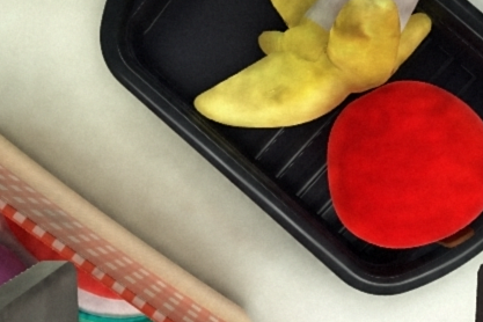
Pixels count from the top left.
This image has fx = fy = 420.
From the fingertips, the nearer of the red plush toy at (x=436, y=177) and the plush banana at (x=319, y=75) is the red plush toy.
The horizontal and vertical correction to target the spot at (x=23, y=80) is 16cm left and 8cm up.
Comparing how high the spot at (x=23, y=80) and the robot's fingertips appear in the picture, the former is higher.
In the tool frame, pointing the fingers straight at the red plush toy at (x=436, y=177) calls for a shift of 7cm right and 2cm up.
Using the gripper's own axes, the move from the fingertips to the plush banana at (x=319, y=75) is 3cm right, 7cm up and 11cm forward.
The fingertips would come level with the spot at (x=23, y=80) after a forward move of 19cm.
